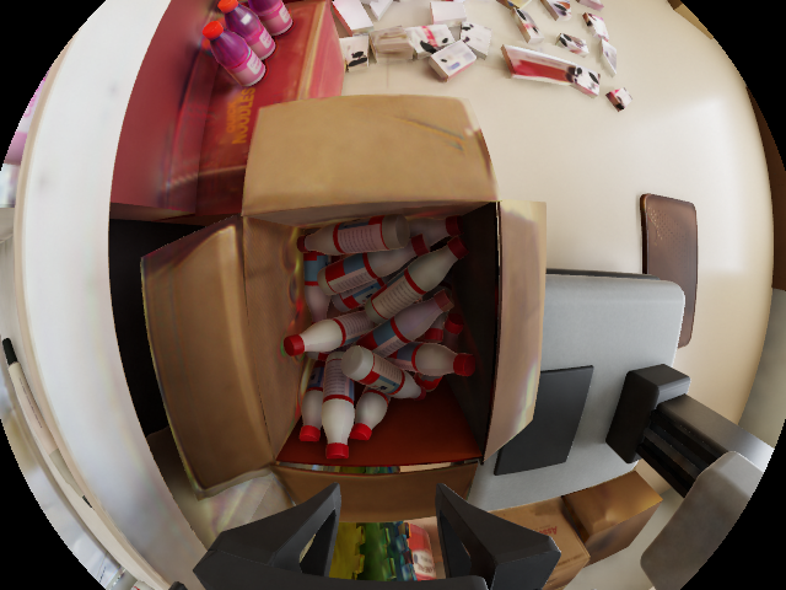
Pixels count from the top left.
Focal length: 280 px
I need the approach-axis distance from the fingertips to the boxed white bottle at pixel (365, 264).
8.8 in
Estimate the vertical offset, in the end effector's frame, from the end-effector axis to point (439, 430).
2.8 in down
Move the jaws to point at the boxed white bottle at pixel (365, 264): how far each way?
1.2 in to the left, 5.1 in up
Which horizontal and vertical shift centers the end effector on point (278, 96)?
6.0 in to the left, 14.3 in up
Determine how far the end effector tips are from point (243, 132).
16.6 in
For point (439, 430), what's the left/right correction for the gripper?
2.3 in to the right
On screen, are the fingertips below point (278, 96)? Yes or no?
yes
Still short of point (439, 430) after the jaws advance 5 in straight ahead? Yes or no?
yes
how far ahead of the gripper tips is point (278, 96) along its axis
7.3 in
